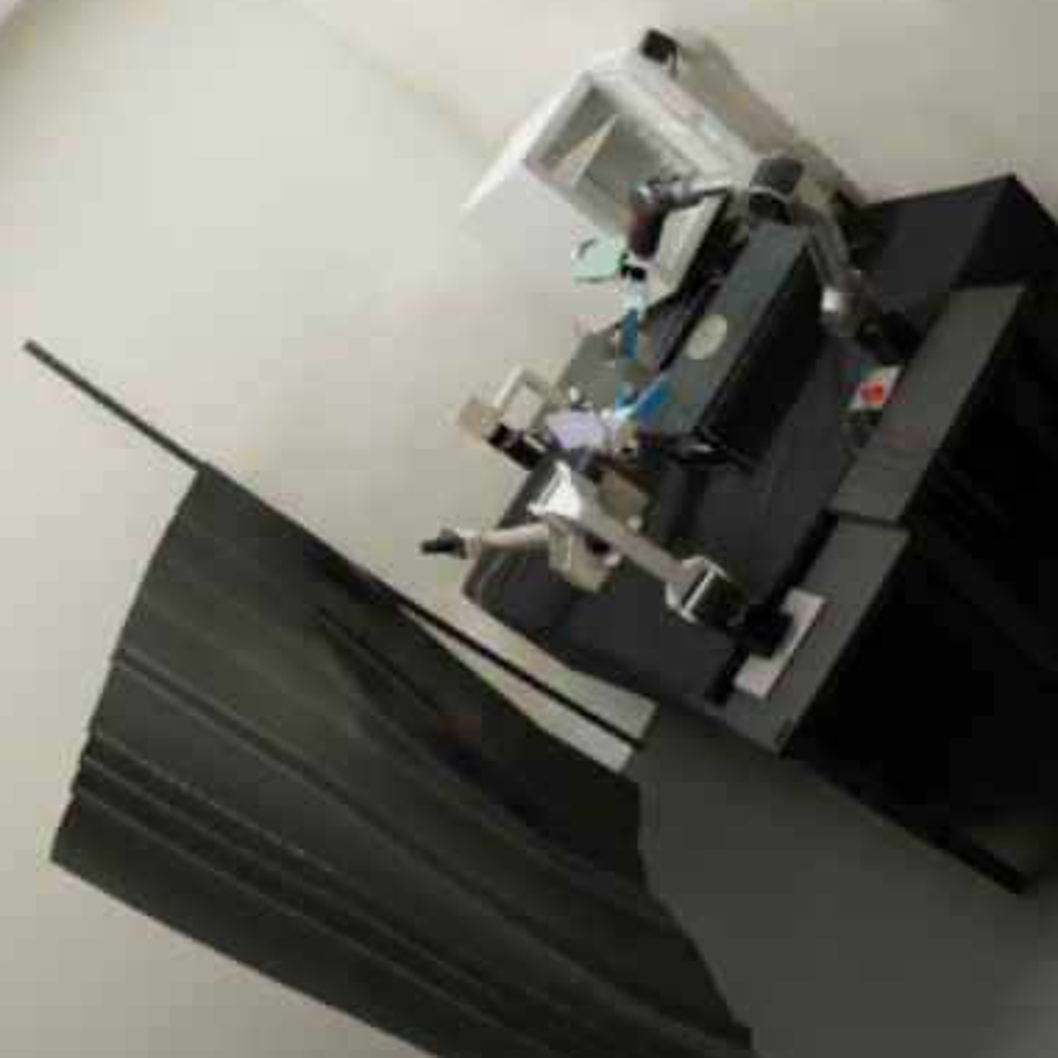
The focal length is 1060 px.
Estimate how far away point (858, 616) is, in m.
1.502
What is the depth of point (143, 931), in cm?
242.6
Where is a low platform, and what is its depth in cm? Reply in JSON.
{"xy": [741, 302], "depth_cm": 204.3}
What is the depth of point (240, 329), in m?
2.634
